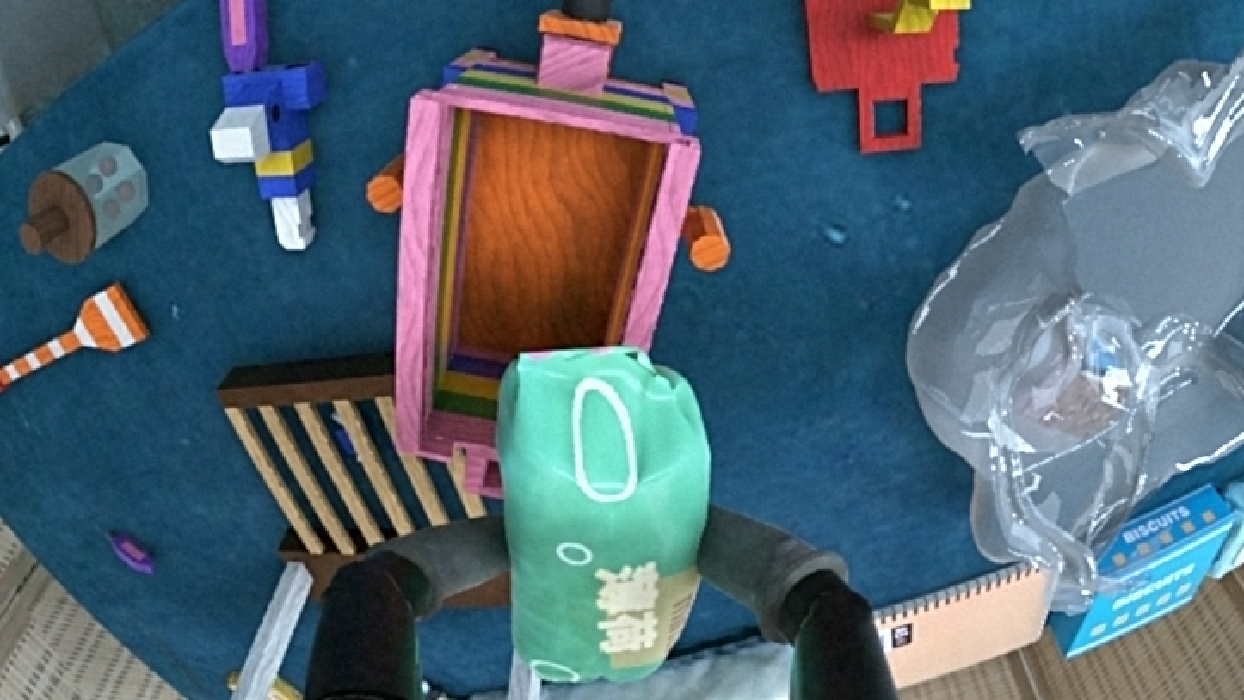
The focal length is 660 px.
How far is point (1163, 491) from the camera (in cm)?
40.2
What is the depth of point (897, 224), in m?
0.299
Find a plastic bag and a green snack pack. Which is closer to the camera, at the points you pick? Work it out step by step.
Plastic bag: pixel (1220, 229), depth ≈ 28.9 cm
Green snack pack: pixel (572, 540), depth ≈ 12.3 cm
Comparison: 12.3 < 28.9
Closer: green snack pack
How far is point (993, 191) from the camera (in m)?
0.288
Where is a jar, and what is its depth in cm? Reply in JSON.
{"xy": [112, 183], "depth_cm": 26.6}
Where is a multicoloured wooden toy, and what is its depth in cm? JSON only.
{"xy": [568, 214], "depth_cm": 25.7}
